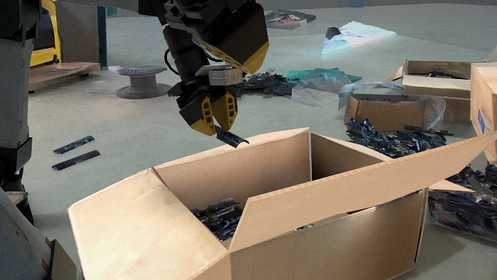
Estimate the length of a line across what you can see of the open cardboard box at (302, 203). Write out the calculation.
True span ~ 50.4 cm
Opposite edges: (73, 203), (426, 203)
Apparent span = 426 - 73 = 353 px
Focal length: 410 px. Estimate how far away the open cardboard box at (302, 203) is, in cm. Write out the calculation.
Distance = focal length * true span / apparent span = 410 * 50.4 / 353 = 58.5 cm
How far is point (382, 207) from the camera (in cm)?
53.9
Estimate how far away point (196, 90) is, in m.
0.68
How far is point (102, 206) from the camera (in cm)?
57.2
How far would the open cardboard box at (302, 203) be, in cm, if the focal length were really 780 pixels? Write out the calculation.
Distance = focal length * true span / apparent span = 780 * 50.4 / 353 = 111.4 cm
